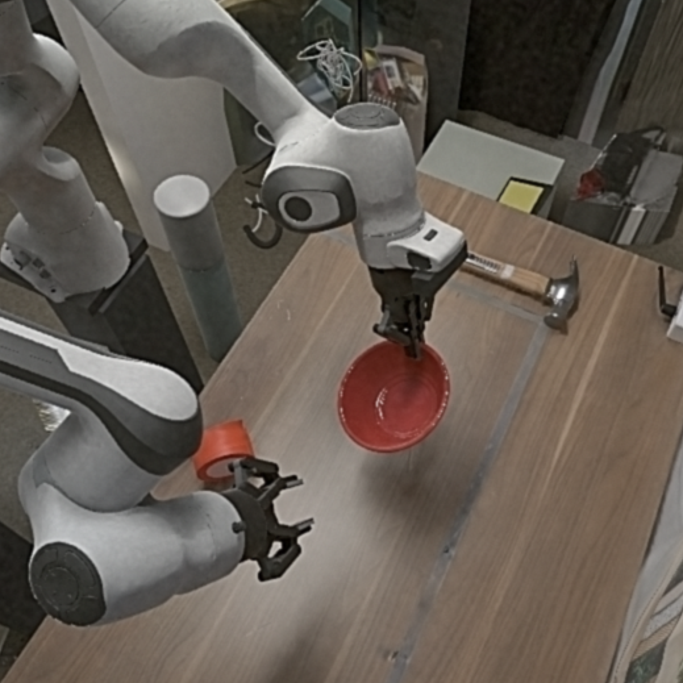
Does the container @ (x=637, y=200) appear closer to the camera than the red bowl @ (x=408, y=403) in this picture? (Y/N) N
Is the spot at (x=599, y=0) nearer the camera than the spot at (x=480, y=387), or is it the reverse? The spot at (x=480, y=387)
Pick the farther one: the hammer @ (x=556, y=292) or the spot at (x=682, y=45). The spot at (x=682, y=45)
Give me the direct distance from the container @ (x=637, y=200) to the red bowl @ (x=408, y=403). 1.64 meters
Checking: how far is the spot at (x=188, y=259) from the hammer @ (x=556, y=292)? 0.93 meters
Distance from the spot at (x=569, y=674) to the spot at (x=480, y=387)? 0.46 meters
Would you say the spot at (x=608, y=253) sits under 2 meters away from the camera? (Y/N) Y
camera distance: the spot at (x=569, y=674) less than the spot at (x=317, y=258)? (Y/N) Y
